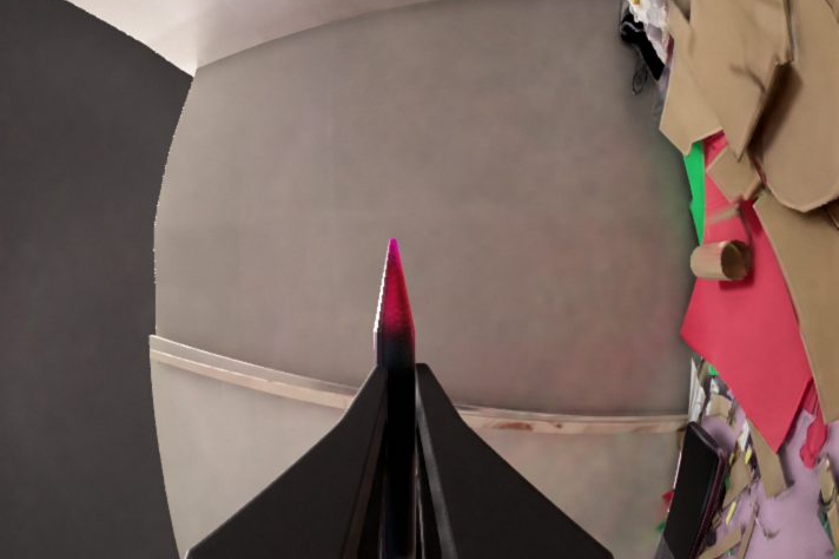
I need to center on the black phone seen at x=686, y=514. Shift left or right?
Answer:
Right.
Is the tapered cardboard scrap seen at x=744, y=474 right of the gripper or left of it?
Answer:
Right.
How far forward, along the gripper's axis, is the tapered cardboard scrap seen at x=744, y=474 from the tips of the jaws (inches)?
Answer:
0.6 in.
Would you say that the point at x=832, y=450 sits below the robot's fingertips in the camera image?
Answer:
Yes.
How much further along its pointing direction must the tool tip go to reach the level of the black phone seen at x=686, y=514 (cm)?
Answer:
3.4 cm.
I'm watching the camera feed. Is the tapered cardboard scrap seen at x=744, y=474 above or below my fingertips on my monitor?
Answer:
Below.
